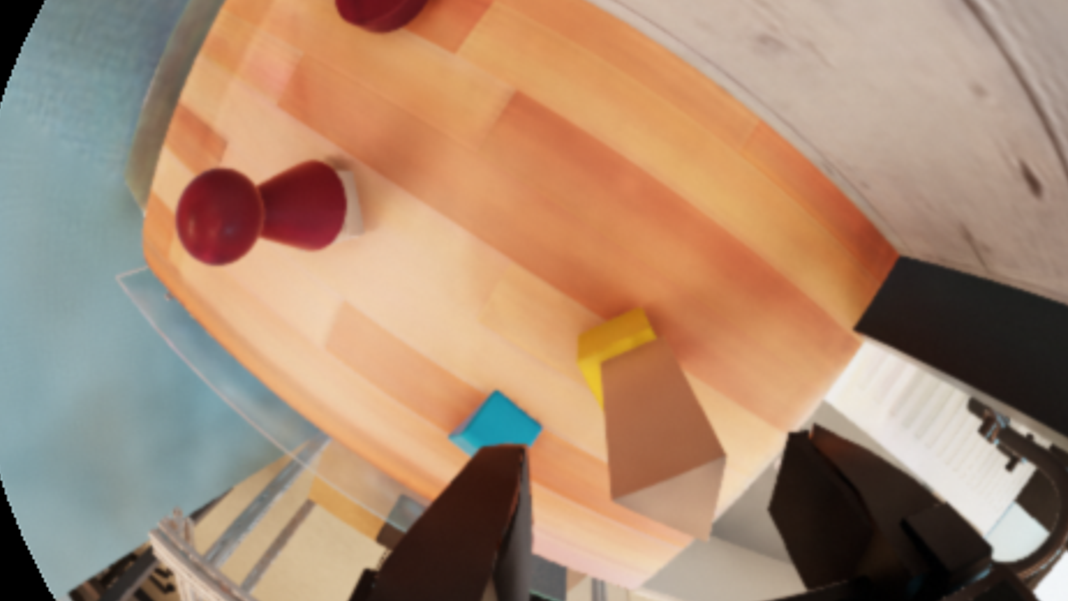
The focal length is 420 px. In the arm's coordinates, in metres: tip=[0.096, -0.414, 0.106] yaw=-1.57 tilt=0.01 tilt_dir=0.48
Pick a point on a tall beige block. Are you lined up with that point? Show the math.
Tall beige block: at (669, 444)
Going straight down, the gripper lands at: (630, 357)
Error right in the picture: about 0.002 m
Error up in the picture: about 0.005 m (measured parallel to the ground, though from here the point appears below the landing spot)
Picture right, in the arm's axes = (cos(yaw), sin(yaw)) = (cos(-1.57), sin(-1.57)) = (0.001, -1.000)
Picture up, in the arm's axes = (-sin(yaw), cos(yaw)) = (1.000, 0.001)
Move = error right * picture right + error up * picture up = 0.002 * (0.001, -1.000) + 0.005 * (1.000, 0.001) = (0.005, -0.002) m
Target = tip + move = (0.096, -0.414) + (0.005, -0.002) = (0.101, -0.416) m
Length of the move = sqrt(0.005^2 + (-0.002)^2) = 0.005 m
Lined up (within 0.02 m)? 0.005 < 0.02, so yes
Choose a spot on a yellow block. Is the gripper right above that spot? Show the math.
Yellow block: at (595, 350)
Going straight down, the gripper lands at: (630, 357)
Error right in the picture: about -0.012 m
Error up in the picture: about 0.002 m
Picture right, in the arm's axes = (cos(yaw), sin(yaw)) = (cos(-1.57), sin(-1.57)) = (0.001, -1.000)
Picture up, in the arm's axes = (-sin(yaw), cos(yaw)) = (1.000, 0.001)
Move = error right * picture right + error up * picture up = -0.012 * (0.001, -1.000) + 0.002 * (1.000, 0.001) = (0.002, 0.012) m
Target = tip + move = (0.096, -0.414) + (0.002, 0.012) = (0.098, -0.402) m
Length of the move = sqrt(0.002^2 + 0.012^2) = 0.012 m
Lined up (within 0.02 m)? 0.012 < 0.02, so yes
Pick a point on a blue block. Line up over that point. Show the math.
Blue block: at (493, 428)
Going straight down, the gripper lands at: (630, 357)
Error right in the picture: about -0.056 m
Error up in the picture: about -0.042 m
Picture right, in the arm's axes = (cos(yaw), sin(yaw)) = (cos(-1.57), sin(-1.57)) = (0.001, -1.000)
Picture up, in the arm's axes = (-sin(yaw), cos(yaw)) = (1.000, 0.001)
Move = error right * picture right + error up * picture up = -0.056 * (0.001, -1.000) + (-0.042) * (1.000, 0.001) = (-0.042, 0.056) m
Target = tip + move = (0.096, -0.414) + (-0.042, 0.056) = (0.054, -0.358) m
Length of the move = sqrt((-0.042)^2 + 0.056^2) = 0.070 m
Lined up before the move (within 0.02 m)? 0.070 >= 0.02, so no
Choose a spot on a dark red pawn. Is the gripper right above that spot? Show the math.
Dark red pawn: at (216, 202)
Going straight down, the gripper lands at: (630, 357)
Error right in the picture: about -0.120 m
Error up in the picture: about 0.061 m
Picture right, in the arm's axes = (cos(yaw), sin(yaw)) = (cos(-1.57), sin(-1.57)) = (0.001, -1.000)
Picture up, in the arm's axes = (-sin(yaw), cos(yaw)) = (1.000, 0.001)
Move = error right * picture right + error up * picture up = -0.120 * (0.001, -1.000) + 0.061 * (1.000, 0.001) = (0.061, 0.120) m
Target = tip + move = (0.096, -0.414) + (0.061, 0.120) = (0.157, -0.294) m
Length of the move = sqrt(0.061^2 + 0.120^2) = 0.135 m
Lined up (within 0.02 m)? 0.135 >= 0.02, so no
